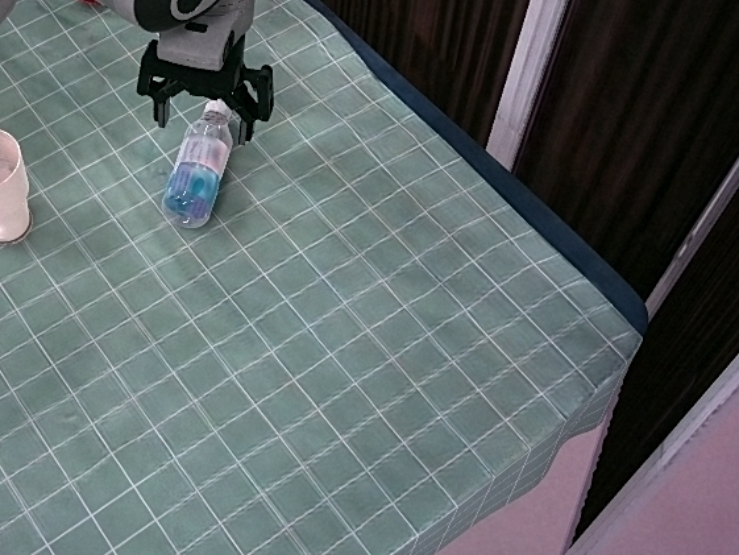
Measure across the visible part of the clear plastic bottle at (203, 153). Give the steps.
Real span ≈ 14.4 cm
Endpoints: (179, 226), (217, 112)
Apparent span = √((217 - 179)² + (226 - 112)²) = 120 px
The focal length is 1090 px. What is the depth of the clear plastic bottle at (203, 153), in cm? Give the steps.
Depth = focal length × real span / apparent span = 1090 × 14.4 / 120 = 130.8 cm
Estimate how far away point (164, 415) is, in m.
1.107
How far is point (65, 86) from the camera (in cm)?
134.1
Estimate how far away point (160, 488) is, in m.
1.066
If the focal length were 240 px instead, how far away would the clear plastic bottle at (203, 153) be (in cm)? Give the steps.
Depth = focal length × real span / apparent span = 240 × 14.4 / 120 = 28.8 cm
